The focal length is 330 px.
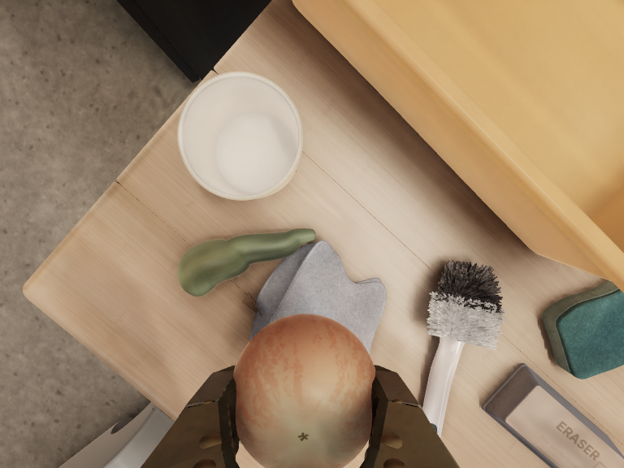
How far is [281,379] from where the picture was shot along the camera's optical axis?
13.3 centimetres

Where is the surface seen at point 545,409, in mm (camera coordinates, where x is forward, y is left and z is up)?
(308, -221, -166)

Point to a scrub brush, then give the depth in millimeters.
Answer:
(460,294), 297 millimeters

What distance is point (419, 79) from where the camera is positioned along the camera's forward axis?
0.195 m

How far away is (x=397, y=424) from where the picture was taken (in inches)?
4.48

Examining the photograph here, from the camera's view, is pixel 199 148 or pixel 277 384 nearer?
pixel 277 384

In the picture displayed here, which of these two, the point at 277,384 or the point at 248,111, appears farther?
the point at 248,111

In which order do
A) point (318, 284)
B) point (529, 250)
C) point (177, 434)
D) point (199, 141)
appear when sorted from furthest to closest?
point (529, 250)
point (318, 284)
point (199, 141)
point (177, 434)

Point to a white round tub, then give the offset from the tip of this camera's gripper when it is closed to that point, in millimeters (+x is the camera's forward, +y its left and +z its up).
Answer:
(262, 122), offset (142, 45, 185)

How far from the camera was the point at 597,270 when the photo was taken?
244mm

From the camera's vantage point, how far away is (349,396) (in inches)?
5.28

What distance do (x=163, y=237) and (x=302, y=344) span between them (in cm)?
24.1

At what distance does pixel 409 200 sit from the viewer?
1.075 ft

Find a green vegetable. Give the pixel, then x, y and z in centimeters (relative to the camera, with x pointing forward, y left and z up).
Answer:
(215,262), at (28.9, 8.6, -2.5)

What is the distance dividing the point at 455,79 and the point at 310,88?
0.140 metres

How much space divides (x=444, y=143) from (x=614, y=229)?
171 mm

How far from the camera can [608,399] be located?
344 millimetres

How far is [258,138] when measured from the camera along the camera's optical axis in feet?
1.047

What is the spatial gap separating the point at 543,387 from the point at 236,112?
393mm

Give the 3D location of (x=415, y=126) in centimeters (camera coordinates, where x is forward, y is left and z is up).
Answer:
(30.3, -9.6, 10.0)
